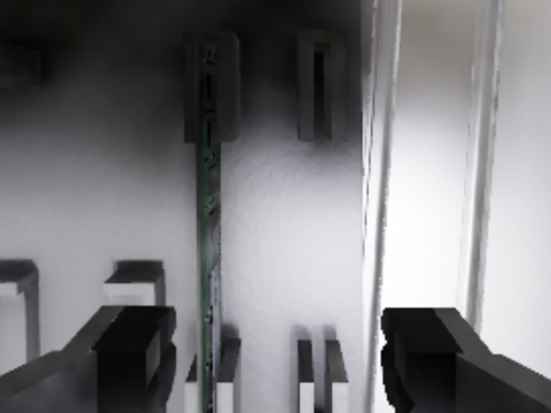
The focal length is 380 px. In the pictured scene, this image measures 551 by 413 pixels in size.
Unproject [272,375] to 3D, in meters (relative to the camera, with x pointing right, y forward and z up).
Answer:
(0.000, 0.164, -0.056)

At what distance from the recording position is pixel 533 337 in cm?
16.7

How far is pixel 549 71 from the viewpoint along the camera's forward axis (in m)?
0.136

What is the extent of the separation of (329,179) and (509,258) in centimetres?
7.9

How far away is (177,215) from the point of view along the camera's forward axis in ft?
0.487

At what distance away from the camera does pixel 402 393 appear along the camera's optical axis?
7.9 centimetres

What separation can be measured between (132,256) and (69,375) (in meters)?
0.086

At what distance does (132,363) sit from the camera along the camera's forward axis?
2.94 inches

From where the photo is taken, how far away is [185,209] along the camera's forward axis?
0.148 metres

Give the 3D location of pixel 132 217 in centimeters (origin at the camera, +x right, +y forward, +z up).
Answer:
(-5.2, 14.9, 0.0)

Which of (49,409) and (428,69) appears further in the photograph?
(428,69)

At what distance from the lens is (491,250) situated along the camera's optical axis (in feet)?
0.516

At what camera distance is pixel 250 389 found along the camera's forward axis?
0.545 ft

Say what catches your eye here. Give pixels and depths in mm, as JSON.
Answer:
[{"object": "ram module", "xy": [207, 359], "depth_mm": 138}]

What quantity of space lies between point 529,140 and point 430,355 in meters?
0.114

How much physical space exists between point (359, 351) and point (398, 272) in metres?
0.032
